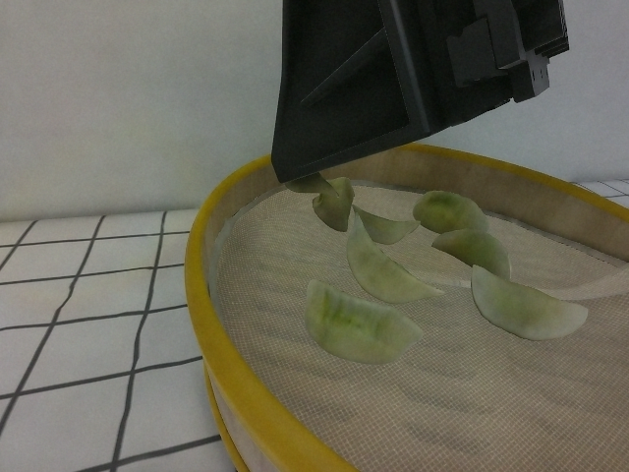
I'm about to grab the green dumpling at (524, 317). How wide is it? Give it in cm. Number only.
2.6
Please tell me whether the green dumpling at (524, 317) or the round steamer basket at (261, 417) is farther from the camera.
green dumpling
